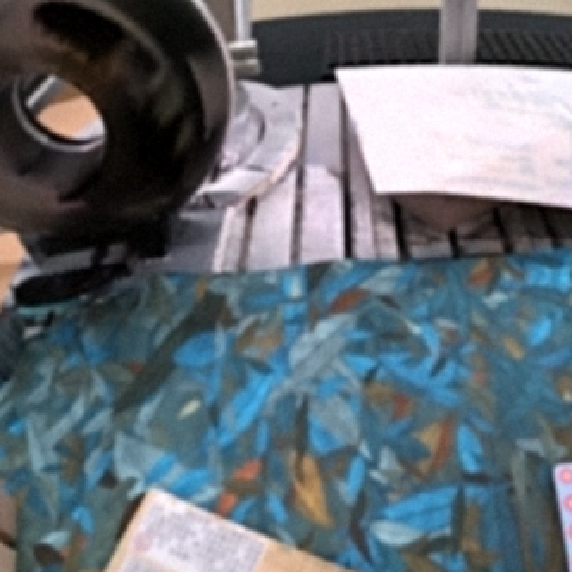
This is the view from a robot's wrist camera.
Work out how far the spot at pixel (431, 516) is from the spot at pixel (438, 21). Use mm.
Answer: 770
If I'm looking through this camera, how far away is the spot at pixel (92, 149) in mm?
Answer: 424
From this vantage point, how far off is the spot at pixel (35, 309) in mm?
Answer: 442
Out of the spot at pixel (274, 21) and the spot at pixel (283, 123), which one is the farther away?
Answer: spot at pixel (274, 21)
